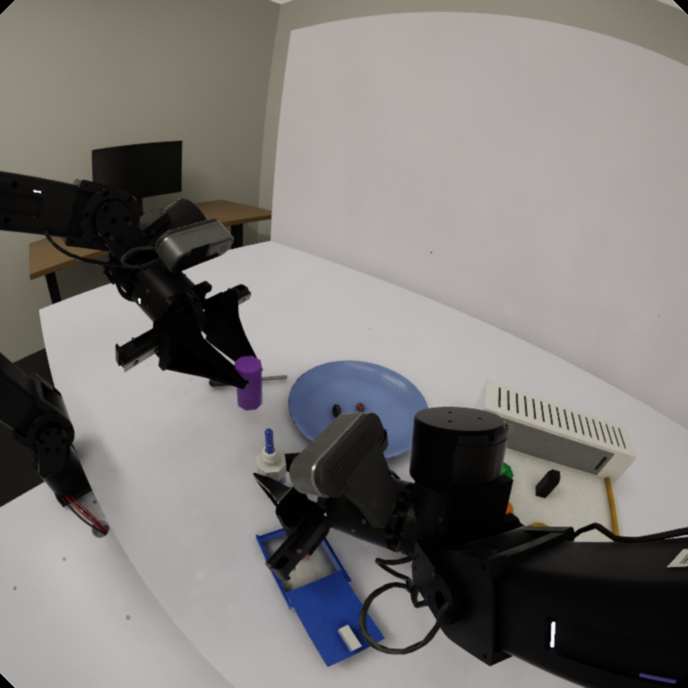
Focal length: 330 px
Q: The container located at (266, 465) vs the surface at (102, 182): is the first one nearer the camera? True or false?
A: true
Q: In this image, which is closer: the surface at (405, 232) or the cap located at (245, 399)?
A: cap located at (245, 399)
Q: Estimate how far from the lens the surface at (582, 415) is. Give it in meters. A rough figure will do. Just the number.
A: 0.34
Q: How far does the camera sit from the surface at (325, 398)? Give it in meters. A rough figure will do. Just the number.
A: 0.46
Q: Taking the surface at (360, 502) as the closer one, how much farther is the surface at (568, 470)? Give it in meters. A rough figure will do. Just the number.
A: 0.13
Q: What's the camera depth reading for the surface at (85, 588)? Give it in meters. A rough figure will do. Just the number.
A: 0.21
